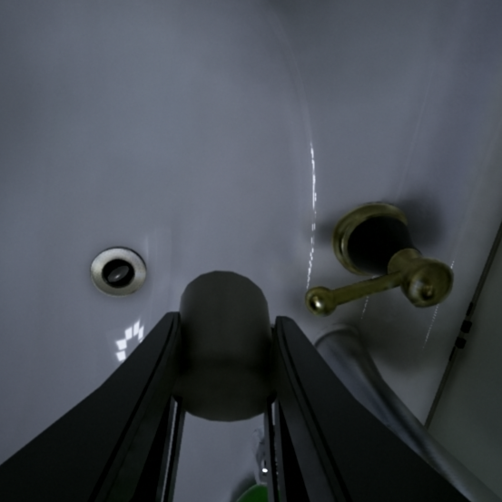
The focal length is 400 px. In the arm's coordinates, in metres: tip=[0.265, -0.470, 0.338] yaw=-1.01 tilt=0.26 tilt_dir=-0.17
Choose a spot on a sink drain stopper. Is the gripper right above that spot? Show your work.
Sink drain stopper: pixel (120, 272)
Spot straight below the gripper: (173, 147)
Error right in the picture ≈ -0.062 m
Error up in the picture ≈ -0.143 m
Picture right, in the arm's axes = (cos(yaw), sin(yaw)) = (cos(-1.01), sin(-1.01)) = (0.532, -0.847)
Picture up, in the arm's axes = (-sin(yaw), cos(yaw)) = (0.847, 0.532)
Move = error right × picture right + error up × picture up = -0.062 × (0.532, -0.847) + (-0.143) × (0.847, 0.532) = (-0.154, -0.024) m
New position = tip + move = (0.265, -0.470) + (-0.154, -0.024) = (0.111, -0.494) m
Distance to move = √((-0.154)² + (-0.024)²) = 0.156 m
Lined up (within 0.02 m)? 0.156 ≥ 0.02, so no
